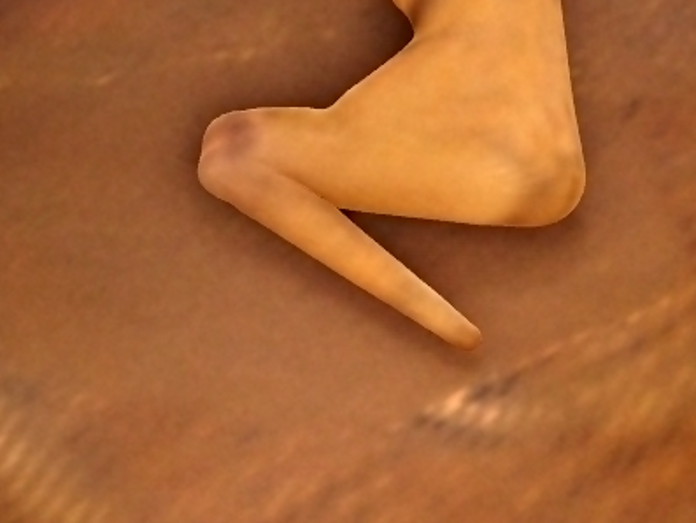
Operator: distance from camera to the orange toy at pixel (482, 83)? In cm, please. Leave out the unit.
Robot: 35.9
Operator: If you stretched a string from the spot at pixel (377, 190) straight to the orange toy at pixel (482, 83), how long would it be? In cm, please. Leave out the unit.
Robot: 2.3
Operator: Please compute the straight-line distance between the spot at pixel (586, 57) and the spot at pixel (132, 304). In cm, please. Leave out the unit.
Robot: 8.4
